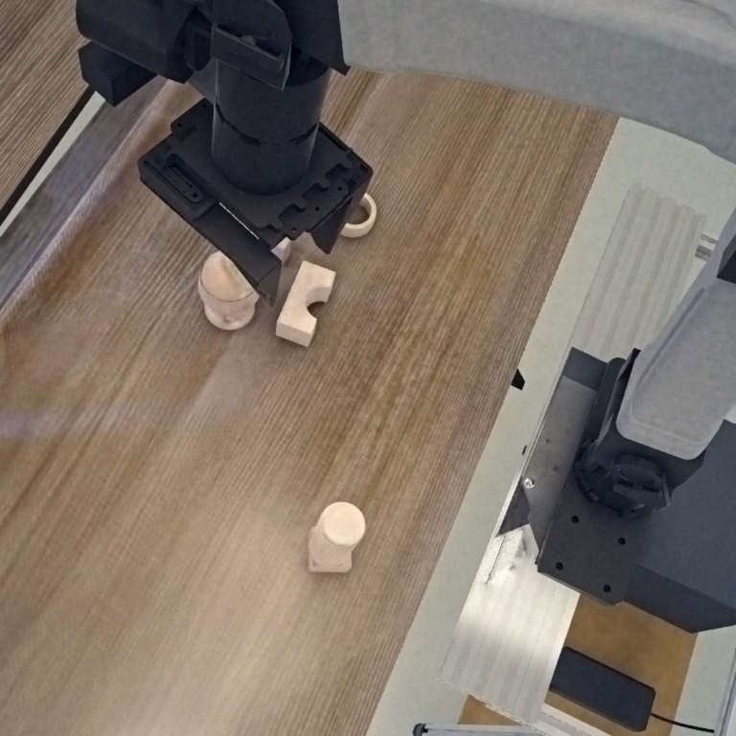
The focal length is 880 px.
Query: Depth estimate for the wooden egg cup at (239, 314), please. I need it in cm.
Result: 73.0 cm
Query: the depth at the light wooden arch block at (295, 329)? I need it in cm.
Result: 71.3 cm
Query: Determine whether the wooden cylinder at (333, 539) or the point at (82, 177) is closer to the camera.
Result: The wooden cylinder at (333, 539)
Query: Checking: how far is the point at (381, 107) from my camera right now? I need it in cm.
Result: 84.4 cm
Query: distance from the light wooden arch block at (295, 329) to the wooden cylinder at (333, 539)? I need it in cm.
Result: 21.1 cm
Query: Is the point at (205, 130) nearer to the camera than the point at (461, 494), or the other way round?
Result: The point at (205, 130)
